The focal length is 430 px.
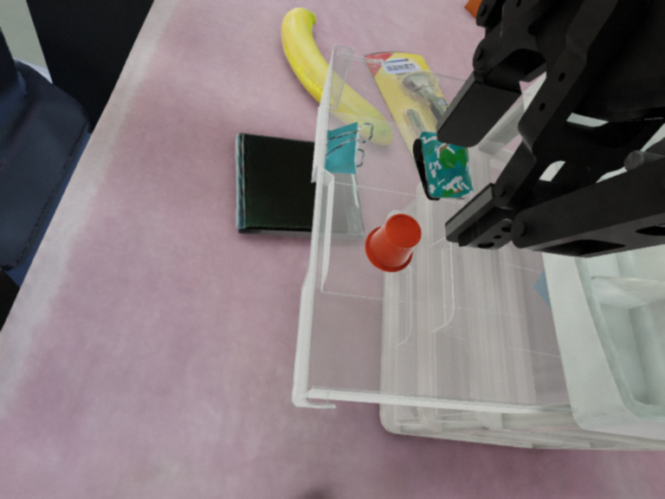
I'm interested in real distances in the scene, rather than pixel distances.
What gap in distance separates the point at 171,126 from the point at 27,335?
21.4 centimetres

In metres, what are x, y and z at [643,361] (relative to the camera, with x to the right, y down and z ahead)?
(0.162, 0.058, 0.223)

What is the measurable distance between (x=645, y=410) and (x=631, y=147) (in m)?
0.116

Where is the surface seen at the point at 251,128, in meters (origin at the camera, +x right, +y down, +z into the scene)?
(-0.082, -0.122, 0.432)

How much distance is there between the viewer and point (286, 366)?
351 millimetres

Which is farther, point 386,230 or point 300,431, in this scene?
point 300,431

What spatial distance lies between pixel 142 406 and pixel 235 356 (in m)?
0.073

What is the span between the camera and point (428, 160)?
0.279 m

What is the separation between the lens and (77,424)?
0.289 metres

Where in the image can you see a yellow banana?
(297, 42)

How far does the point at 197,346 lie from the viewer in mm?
334

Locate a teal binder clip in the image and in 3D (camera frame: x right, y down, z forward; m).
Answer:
[344, 156], at (0.008, -0.060, 0.276)

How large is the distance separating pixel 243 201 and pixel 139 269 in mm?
105

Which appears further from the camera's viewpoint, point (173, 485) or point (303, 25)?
point (303, 25)

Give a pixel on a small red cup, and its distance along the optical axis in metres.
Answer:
(383,247), 0.249 metres

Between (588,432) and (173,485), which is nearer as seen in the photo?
(588,432)

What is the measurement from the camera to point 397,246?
0.239 m

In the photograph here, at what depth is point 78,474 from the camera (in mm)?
279

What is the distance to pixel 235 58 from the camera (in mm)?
461

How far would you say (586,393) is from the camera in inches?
7.74
